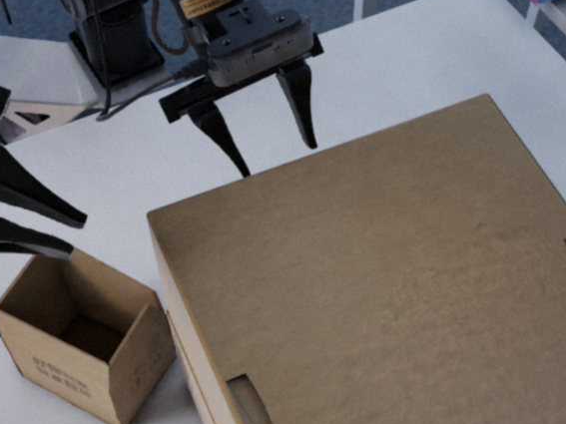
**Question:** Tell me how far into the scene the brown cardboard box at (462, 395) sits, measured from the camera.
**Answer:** 59.7 cm

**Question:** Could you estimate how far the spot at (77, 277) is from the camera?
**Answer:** 87.9 cm

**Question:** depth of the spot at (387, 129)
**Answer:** 71.6 cm

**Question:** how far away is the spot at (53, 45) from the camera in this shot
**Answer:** 117.1 cm

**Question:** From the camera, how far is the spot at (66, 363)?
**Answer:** 81.5 cm

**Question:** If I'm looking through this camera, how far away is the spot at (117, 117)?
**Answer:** 108.9 cm

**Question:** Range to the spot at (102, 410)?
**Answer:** 86.8 cm

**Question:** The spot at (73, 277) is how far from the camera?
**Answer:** 88.4 cm

